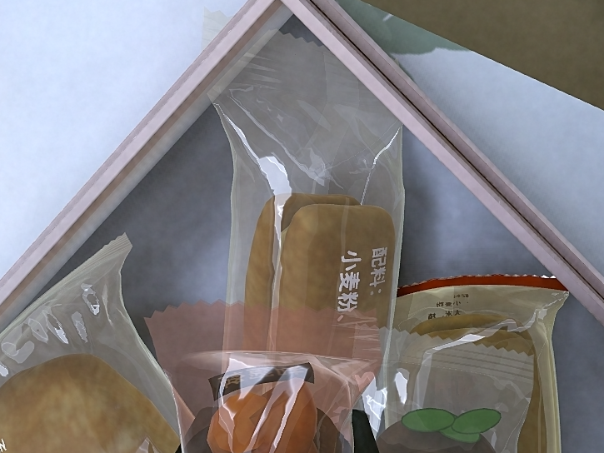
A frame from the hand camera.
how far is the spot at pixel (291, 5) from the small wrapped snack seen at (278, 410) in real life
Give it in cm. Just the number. 6.5
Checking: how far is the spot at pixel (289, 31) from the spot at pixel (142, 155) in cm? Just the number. 6.3
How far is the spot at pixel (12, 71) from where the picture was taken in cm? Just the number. 18.9
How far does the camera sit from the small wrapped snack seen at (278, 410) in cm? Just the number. 9.0
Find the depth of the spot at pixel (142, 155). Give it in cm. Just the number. 13.4
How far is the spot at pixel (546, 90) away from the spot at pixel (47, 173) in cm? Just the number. 13.8
